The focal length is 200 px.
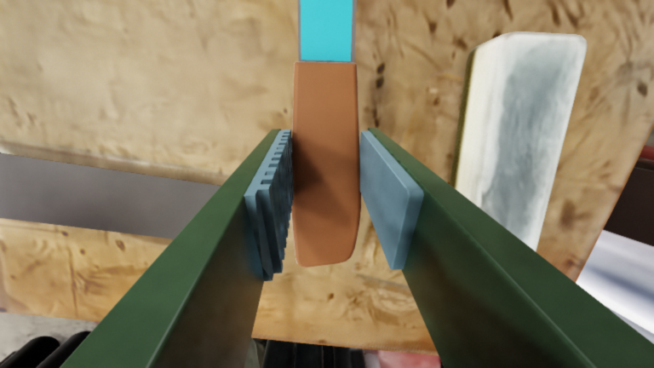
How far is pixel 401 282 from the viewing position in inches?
8.03

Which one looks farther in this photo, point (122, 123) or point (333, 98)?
point (122, 123)

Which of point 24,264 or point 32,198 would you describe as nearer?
point 32,198

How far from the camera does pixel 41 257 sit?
182 mm

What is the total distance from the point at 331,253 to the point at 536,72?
18.0cm

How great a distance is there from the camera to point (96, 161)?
0.17 m

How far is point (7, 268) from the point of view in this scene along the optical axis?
18.3 centimetres

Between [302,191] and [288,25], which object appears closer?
[302,191]

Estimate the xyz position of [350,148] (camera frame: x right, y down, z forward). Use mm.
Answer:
(9, -14, 78)

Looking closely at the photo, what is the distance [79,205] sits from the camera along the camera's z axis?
5.86 inches

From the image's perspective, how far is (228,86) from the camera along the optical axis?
159mm

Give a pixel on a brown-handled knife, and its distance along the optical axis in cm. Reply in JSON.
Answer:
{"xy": [316, 100], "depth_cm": 7.4}

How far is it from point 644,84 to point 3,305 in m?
0.60

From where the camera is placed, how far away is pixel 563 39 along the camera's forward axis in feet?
0.43

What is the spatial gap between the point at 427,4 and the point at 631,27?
16.7 centimetres

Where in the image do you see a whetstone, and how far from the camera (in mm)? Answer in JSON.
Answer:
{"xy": [494, 142], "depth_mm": 145}

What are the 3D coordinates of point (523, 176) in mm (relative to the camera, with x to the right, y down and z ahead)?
(147, -5, 153)

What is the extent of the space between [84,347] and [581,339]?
41 mm

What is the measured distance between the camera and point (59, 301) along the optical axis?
7.59 inches
